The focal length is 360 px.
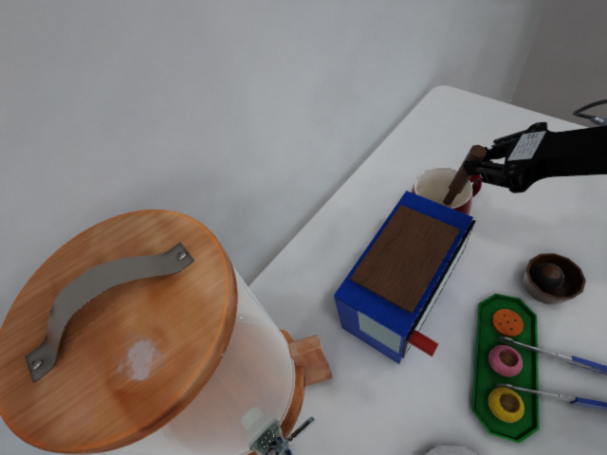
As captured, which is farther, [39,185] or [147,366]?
[39,185]

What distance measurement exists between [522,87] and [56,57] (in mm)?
1559

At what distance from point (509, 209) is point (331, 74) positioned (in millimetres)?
351

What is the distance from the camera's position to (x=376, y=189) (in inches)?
25.24

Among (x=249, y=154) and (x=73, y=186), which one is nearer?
(x=73, y=186)

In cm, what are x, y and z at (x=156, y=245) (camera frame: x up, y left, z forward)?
(-1.2, 9.9, 24.2)

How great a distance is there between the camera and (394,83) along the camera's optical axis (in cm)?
63.6

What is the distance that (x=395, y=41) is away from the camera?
0.573 meters

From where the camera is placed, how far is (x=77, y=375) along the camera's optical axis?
200 millimetres

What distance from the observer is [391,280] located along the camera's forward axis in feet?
1.353

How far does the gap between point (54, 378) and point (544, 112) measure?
5.482 ft

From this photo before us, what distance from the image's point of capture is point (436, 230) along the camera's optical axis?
438mm

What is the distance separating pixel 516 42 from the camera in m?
1.088

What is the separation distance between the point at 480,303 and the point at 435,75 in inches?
19.72

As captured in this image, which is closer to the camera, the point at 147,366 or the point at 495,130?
the point at 147,366

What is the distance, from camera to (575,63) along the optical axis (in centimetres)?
119.7

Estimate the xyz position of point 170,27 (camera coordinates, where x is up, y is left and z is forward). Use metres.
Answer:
(0.167, 0.111, 0.299)
